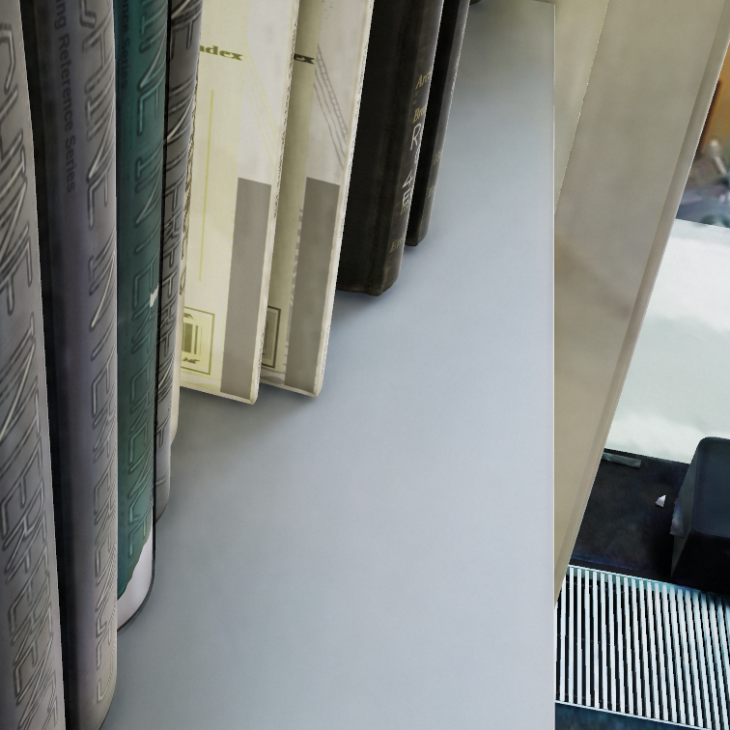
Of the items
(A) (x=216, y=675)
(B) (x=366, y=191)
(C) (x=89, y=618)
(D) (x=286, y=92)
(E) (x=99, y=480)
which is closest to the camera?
(E) (x=99, y=480)

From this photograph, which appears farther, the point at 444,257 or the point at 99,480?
the point at 444,257

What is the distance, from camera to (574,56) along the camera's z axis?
0.884m

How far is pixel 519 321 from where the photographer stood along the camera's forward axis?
551mm

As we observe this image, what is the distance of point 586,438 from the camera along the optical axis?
43.93 inches

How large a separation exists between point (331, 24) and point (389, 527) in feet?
0.547

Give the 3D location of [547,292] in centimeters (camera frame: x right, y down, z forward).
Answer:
(8.2, -3.2, 57.3)

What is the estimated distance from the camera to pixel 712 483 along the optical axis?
2177 millimetres

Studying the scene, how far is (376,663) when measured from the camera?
0.389 meters

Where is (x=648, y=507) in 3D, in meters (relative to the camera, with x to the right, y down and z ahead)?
(0.509, 0.256, 2.308)

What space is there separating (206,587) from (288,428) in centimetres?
8.6

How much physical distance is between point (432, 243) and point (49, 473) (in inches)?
13.49

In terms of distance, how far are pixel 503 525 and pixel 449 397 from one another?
0.235ft

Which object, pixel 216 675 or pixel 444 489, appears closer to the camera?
pixel 216 675

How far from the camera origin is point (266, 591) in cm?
40.6

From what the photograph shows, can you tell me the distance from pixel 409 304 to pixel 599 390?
0.565 meters

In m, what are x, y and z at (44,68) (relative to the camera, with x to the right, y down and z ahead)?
(-0.055, -0.051, 0.222)

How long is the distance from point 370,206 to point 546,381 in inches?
3.96

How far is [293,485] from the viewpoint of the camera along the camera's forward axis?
0.448 metres

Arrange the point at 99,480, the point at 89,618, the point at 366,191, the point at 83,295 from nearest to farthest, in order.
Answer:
the point at 83,295 → the point at 99,480 → the point at 89,618 → the point at 366,191

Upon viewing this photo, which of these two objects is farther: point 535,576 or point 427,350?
point 427,350

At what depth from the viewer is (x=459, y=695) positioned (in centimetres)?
38.3

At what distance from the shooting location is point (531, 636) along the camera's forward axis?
15.98 inches
